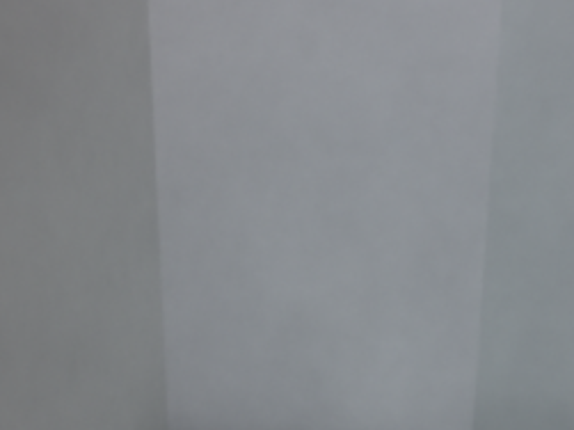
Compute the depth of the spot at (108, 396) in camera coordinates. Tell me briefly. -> About 39.9 centimetres from the camera.
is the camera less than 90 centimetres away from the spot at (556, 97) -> Yes
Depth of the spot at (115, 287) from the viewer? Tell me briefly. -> The spot at (115, 287) sits about 41.9 centimetres away.
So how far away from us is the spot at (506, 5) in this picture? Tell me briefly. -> The camera is 46.2 centimetres from the spot at (506, 5).
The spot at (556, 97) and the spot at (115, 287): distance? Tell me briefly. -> Around 37.1 centimetres, point to point.
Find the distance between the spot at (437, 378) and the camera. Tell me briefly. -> I'd estimate 47.8 centimetres.
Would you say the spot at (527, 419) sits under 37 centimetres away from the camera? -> No
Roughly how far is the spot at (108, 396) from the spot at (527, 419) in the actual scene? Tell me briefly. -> That's roughly 35.3 centimetres.
